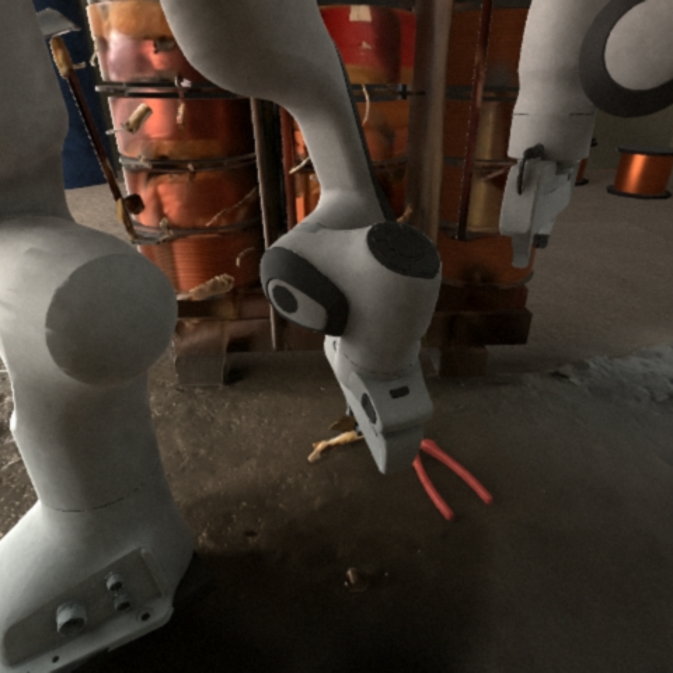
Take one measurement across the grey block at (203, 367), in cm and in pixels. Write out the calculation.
True size ≈ 9.5 cm
Opposite edges: (175, 369), (229, 367)
Apparent size = √((229 - 175)² + (369 - 367)²) = 54 px
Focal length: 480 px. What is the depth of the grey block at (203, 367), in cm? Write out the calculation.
Depth = focal length × true size / apparent size = 480 × 9.5 / 54 = 84.4 cm
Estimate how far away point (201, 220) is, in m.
0.760
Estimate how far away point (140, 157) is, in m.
0.682
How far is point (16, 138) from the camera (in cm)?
29.5
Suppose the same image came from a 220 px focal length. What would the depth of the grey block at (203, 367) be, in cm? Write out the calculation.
Depth = focal length × true size / apparent size = 220 × 9.5 / 54 = 38.7 cm
